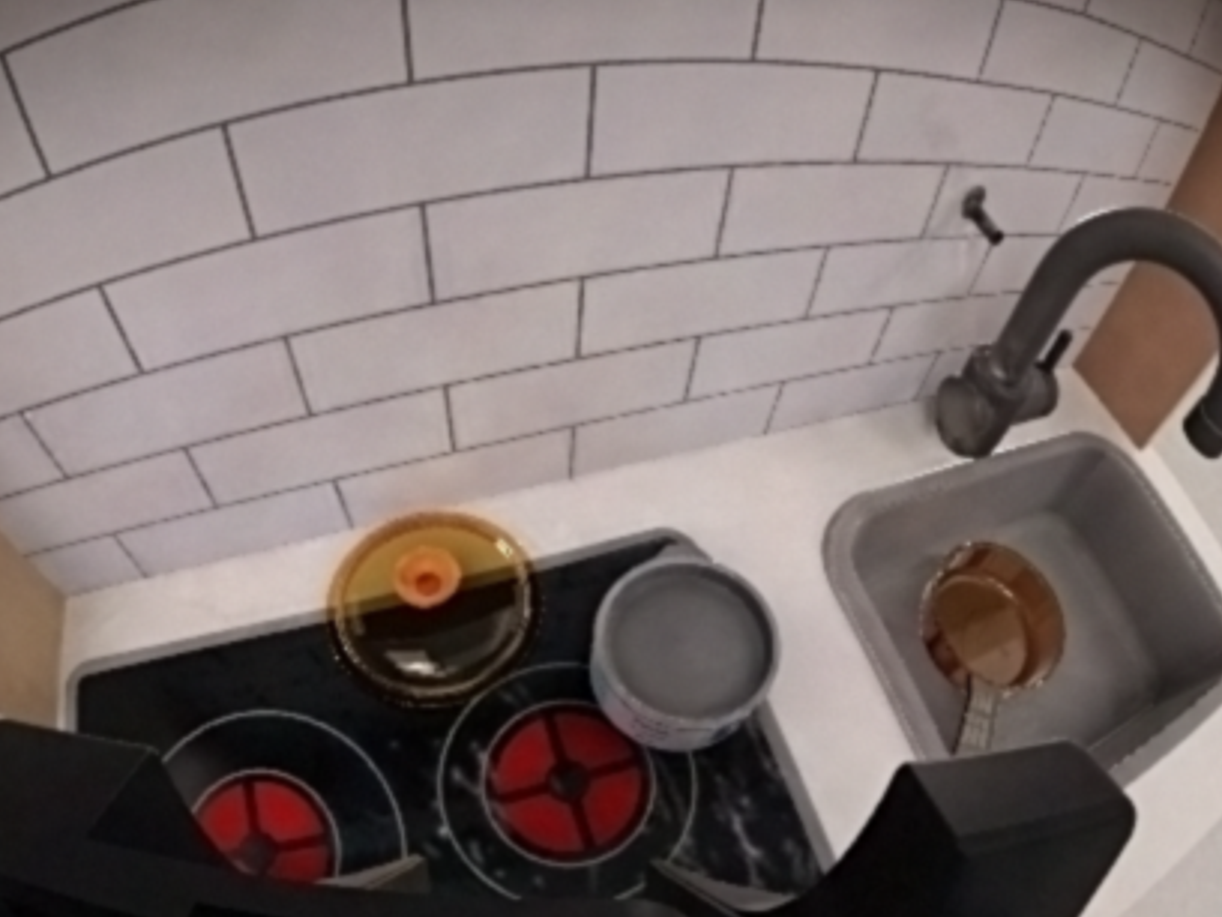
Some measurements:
In this picture, how far from the camera is the amber glass lid at pixel column 438, row 621? (Unit: metres) Number only.
Answer:
0.250
What would you say the width of the amber glass lid at pixel column 438, row 621 is? (Unit: metres) Number only.
Answer:
0.084
Is the round grey container at pixel column 687, row 684 small enough across to fit a 0.03 m opening?
Answer:
No
Depth of the amber pot from the viewer? (Unit: metres) Number only.
Answer:
0.335
